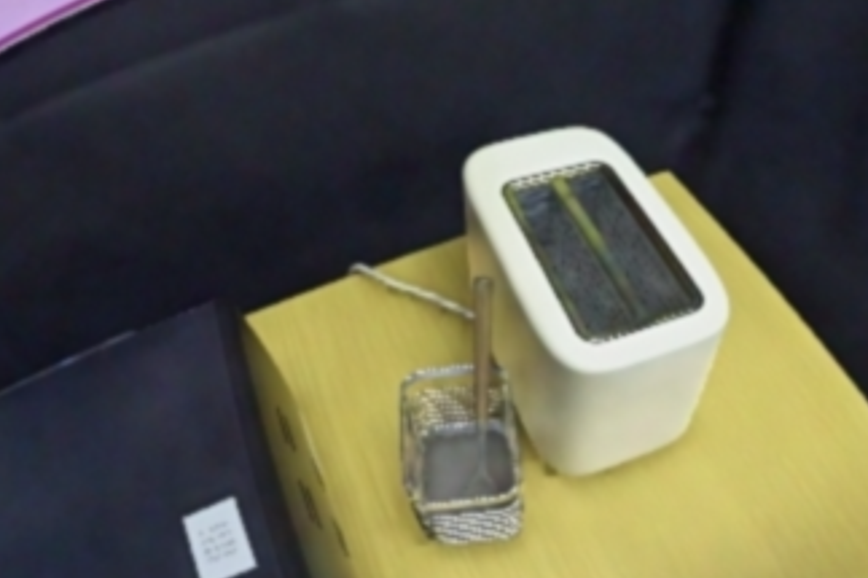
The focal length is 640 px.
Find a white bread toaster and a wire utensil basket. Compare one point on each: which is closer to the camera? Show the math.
White bread toaster: at (635, 350), depth ≈ 36.5 cm
Wire utensil basket: at (447, 471), depth ≈ 48.6 cm
Comparison: 36.5 < 48.6
Closer to the camera: white bread toaster
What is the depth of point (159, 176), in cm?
56.0
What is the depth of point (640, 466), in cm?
49.8
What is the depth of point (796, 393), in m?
0.536
